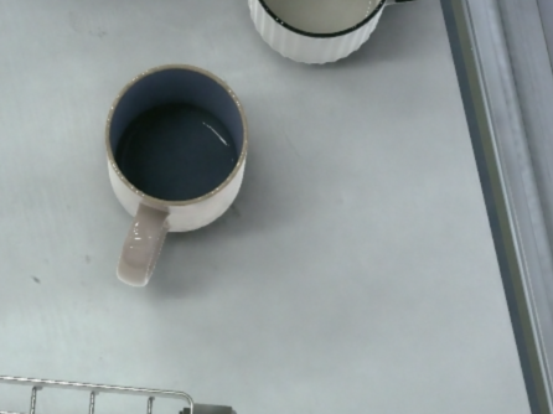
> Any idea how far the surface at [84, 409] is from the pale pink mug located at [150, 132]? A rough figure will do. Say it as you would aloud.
Eighteen centimetres
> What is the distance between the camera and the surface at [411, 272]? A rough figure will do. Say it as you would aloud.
One hundred ninety centimetres
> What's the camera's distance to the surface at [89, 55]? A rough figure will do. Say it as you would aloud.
One hundred ninety-one centimetres
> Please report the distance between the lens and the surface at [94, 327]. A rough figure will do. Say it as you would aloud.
One hundred eighty-eight centimetres
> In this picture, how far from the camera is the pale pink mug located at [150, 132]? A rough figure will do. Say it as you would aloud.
One hundred eighty-nine centimetres
